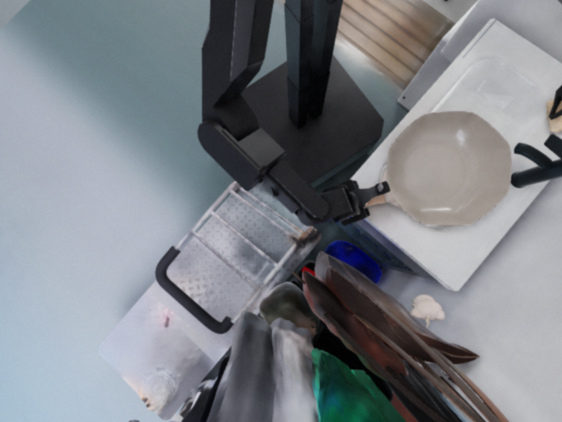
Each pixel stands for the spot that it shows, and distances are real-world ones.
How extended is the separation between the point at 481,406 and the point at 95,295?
181.9 centimetres

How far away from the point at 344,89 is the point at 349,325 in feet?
3.972

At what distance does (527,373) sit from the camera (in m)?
0.478

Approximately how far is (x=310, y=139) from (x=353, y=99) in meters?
0.298

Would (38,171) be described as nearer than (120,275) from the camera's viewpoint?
No

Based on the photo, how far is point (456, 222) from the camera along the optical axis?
0.757m

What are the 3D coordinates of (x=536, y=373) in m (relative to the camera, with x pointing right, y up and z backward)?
(0.418, -0.264, -0.466)

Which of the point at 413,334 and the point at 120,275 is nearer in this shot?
the point at 413,334

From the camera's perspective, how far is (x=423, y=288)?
98.5 centimetres

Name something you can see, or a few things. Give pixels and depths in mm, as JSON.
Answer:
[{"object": "brown leather bag", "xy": [379, 315], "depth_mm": 569}, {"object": "beige pan", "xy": [449, 189], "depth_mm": 821}]

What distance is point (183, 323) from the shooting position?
1361mm

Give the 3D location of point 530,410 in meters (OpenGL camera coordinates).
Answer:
(0.378, -0.302, -0.432)

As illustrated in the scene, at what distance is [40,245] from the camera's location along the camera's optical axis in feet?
5.426

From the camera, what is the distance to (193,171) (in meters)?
1.658

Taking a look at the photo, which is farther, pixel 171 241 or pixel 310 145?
pixel 171 241

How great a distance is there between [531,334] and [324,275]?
1.275 ft

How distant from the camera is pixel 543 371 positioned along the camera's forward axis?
459mm

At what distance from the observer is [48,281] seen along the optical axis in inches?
63.97
